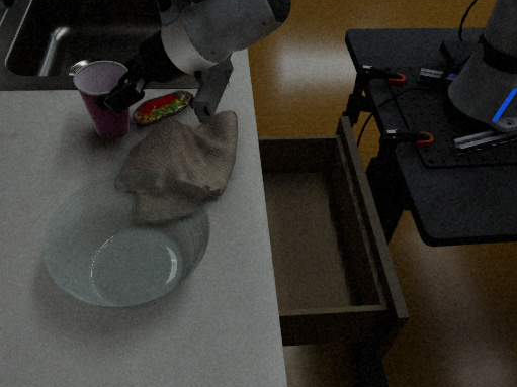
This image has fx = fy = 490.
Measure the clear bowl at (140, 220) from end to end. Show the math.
True span: about 20.5 cm
Endpoints: (70, 294), (184, 181)
Apparent span = sqrt((184 - 70)^2 + (294 - 181)^2) = 161 px
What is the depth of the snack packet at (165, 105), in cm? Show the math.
True span: about 12.4 cm
Endpoints: (133, 119), (193, 94)
Apparent span = sqrt((193 - 133)^2 + (119 - 94)^2) = 65 px
Depth = focal length * true span / apparent span = 490 * 12.4 / 65 = 93.5 cm
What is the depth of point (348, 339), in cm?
81.9
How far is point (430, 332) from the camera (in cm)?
156.6
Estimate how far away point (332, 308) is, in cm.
74.4
